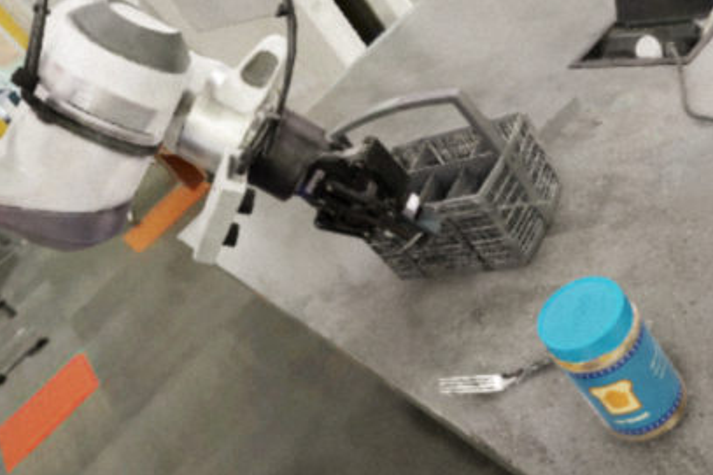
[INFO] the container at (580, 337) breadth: 7.0 centimeters
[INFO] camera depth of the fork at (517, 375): 73.3 centimeters
